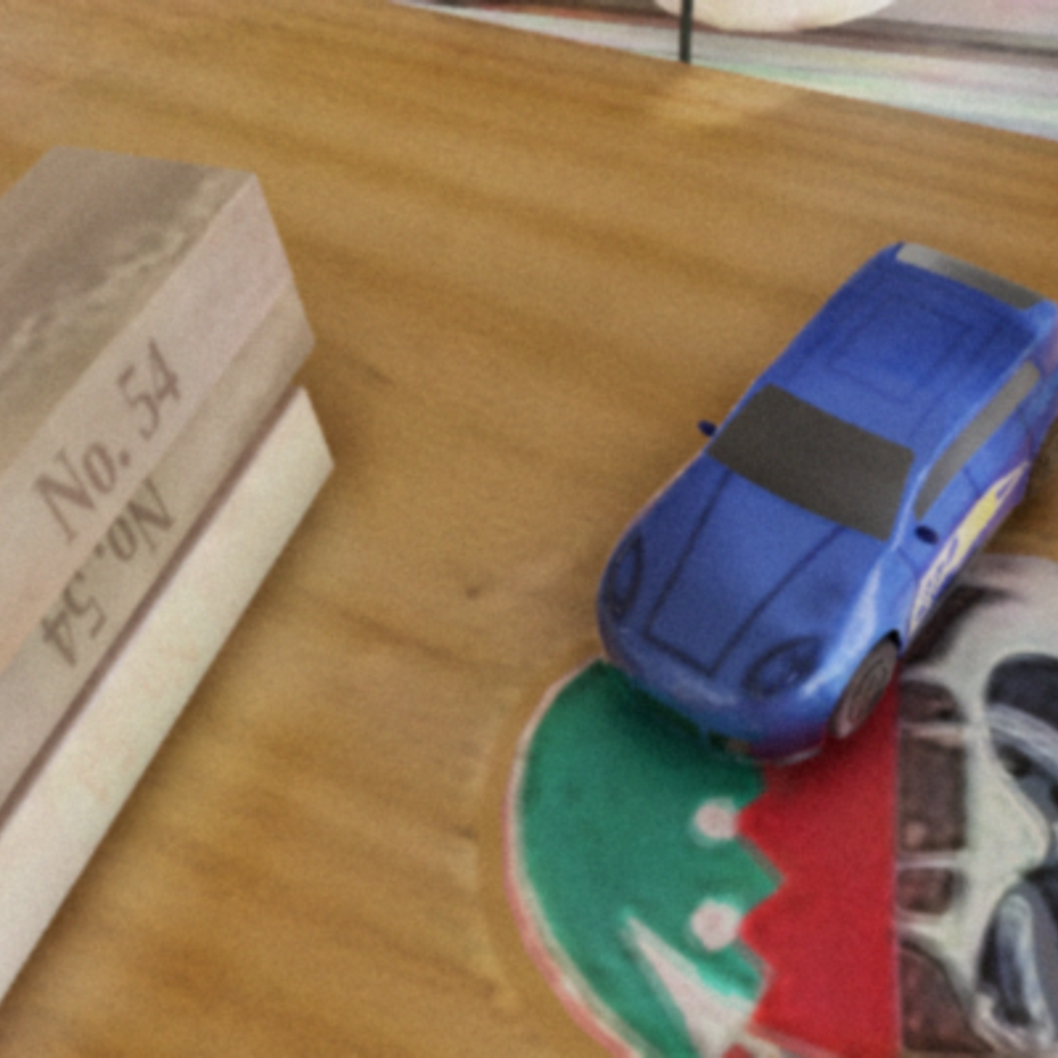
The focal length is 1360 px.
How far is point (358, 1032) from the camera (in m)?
0.128
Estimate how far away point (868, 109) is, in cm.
22.4
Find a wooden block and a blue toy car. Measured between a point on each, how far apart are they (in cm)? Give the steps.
Wooden block: at (25, 871), depth ≈ 13.1 cm
Blue toy car: at (897, 456), depth ≈ 14.2 cm
Difference across the image ≈ 9.5 cm
Depth difference = 14.2 - 13.1 = 1.1 cm
Total distance = sqrt(difference across the image^2 + depth difference^2) = sqrt(9.5^2 + 1.1^2) = 9.6 cm
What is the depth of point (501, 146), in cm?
22.1
